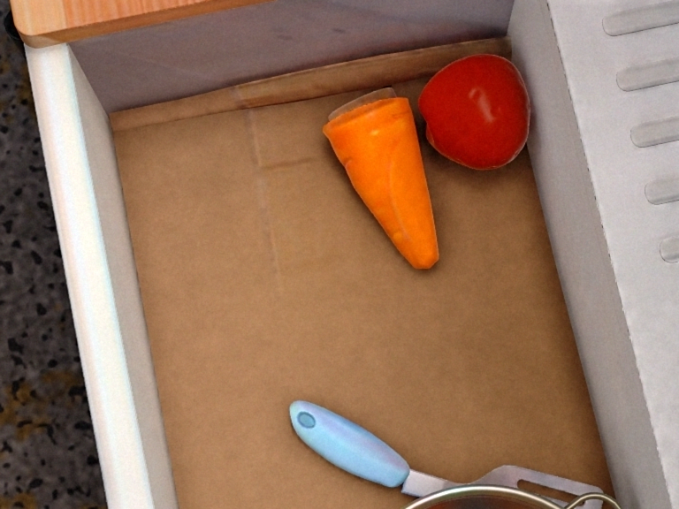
* **depth to the spot at pixel (29, 178) (inches):** 40.9
* **the orange carrot at (370, 157) depth (from camera) (inches):** 22.0
* **sensor-to-red fruit at (492, 120) distance (inches):** 21.7
